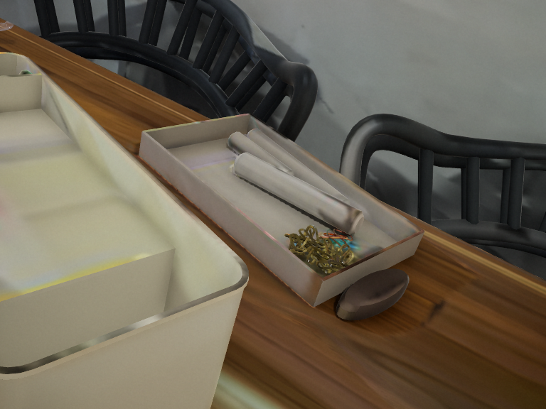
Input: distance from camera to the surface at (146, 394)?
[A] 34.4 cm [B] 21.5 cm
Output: [B] 21.5 cm
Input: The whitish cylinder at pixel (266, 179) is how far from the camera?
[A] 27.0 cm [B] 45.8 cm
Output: [B] 45.8 cm
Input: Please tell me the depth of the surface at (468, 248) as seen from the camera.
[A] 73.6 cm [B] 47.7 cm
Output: [B] 47.7 cm
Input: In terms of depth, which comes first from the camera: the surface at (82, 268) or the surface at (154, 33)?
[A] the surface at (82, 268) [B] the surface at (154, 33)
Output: [A] the surface at (82, 268)
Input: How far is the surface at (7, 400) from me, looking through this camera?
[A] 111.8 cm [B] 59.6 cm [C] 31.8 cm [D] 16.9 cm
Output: [D] 16.9 cm
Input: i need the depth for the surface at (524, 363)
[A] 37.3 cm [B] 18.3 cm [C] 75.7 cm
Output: [A] 37.3 cm
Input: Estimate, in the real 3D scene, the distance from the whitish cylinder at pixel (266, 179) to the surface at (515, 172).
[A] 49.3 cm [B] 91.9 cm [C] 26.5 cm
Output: [C] 26.5 cm
